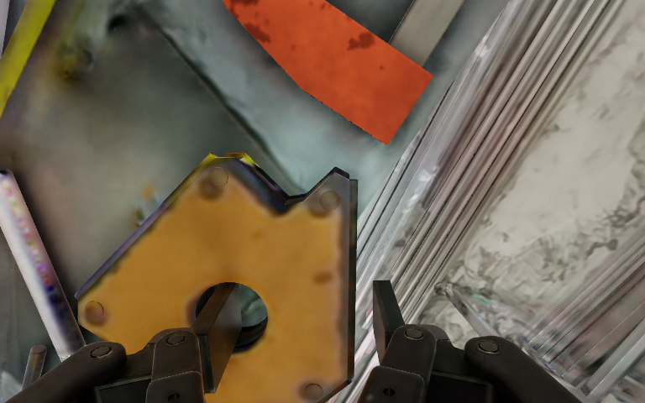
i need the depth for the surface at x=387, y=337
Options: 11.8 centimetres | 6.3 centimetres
11.8 centimetres
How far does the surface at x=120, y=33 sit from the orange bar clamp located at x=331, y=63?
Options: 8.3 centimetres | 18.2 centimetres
8.3 centimetres
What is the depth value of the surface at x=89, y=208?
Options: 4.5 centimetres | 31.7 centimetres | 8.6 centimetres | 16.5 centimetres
16.5 centimetres
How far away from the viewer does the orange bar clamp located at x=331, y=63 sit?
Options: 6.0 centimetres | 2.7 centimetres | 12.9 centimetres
12.9 centimetres
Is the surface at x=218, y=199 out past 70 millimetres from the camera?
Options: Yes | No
Yes
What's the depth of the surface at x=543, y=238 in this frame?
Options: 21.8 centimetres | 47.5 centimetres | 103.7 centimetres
103.7 centimetres
